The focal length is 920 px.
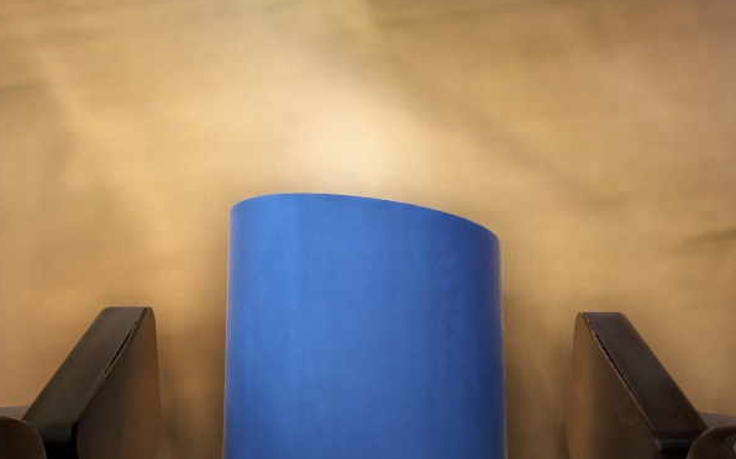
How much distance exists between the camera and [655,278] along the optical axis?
0.147 meters

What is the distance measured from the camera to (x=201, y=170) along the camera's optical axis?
0.487 feet

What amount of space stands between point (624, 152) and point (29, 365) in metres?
0.101

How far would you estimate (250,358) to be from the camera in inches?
4.46

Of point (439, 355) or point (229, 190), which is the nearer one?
point (439, 355)

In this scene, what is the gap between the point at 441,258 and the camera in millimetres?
112

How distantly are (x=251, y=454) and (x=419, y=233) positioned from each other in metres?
0.034

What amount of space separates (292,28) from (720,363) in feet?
0.287

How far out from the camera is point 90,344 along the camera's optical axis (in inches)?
4.47

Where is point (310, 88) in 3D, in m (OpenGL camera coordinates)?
(-0.009, 0.023, -0.151)

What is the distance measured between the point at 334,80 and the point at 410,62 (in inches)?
0.51

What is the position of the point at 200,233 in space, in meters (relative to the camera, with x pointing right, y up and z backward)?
(-0.027, -0.001, -0.147)

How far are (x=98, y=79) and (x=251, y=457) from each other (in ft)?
0.238

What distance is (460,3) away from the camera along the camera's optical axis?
15.4cm

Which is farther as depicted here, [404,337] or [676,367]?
[676,367]

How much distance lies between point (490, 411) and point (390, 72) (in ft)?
0.205

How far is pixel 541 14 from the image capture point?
6.05 inches

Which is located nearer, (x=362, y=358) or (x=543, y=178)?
(x=362, y=358)

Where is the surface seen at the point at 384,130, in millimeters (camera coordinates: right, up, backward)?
(3, 16, -150)

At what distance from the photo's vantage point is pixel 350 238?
110 millimetres

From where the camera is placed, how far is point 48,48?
0.152m
